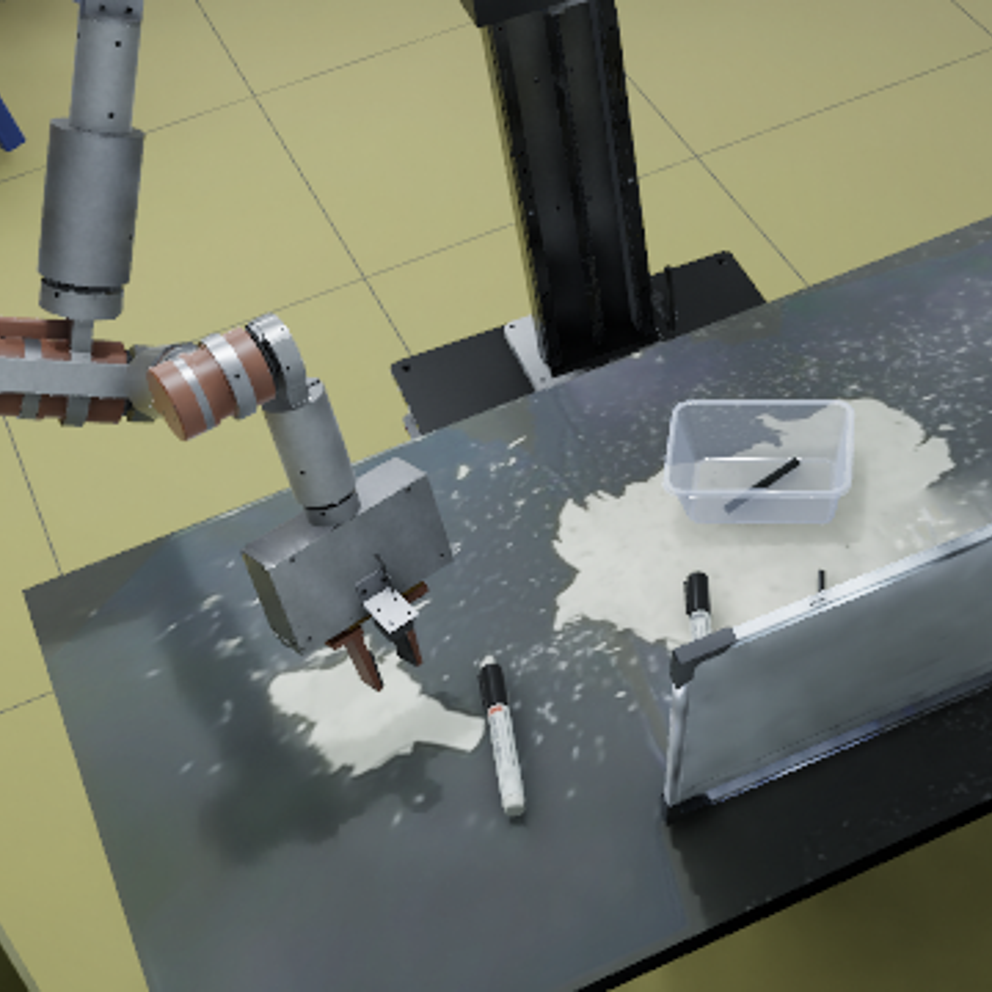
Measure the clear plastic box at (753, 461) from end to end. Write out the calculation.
Actual span ≈ 16.1 cm
Endpoints: (667, 461), (850, 461)
Span in pixels = 850 − 667 = 183 px
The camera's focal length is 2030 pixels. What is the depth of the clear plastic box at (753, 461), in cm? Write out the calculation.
Distance = focal length × actual span / span in pixels = 2030 × 16.1 / 183 = 178.6 cm
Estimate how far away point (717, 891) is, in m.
1.54
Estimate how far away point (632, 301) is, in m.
2.44
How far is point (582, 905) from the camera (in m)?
1.54
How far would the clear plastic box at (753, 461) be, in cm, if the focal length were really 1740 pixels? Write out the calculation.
Distance = focal length × actual span / span in pixels = 1740 × 16.1 / 183 = 153.1 cm
